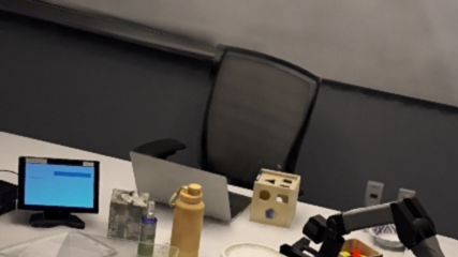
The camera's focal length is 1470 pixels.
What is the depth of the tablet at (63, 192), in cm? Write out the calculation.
Real size ~ 25.4 cm
Endpoints: (17, 191), (98, 194)
Apparent size = sqrt((98 - 17)**2 + (194 - 191)**2) = 81 px
Distance = focal length * real size / apparent size = 1470 * 25.4 / 81 = 461.0 cm
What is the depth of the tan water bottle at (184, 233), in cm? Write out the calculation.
Real size ~ 8.8 cm
Endpoints: (171, 232), (200, 235)
Apparent size = sqrt((200 - 171)**2 + (235 - 232)**2) = 29 px
Distance = focal length * real size / apparent size = 1470 * 8.8 / 29 = 446.1 cm
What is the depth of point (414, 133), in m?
6.057
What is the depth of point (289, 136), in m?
5.729
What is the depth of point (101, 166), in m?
5.179
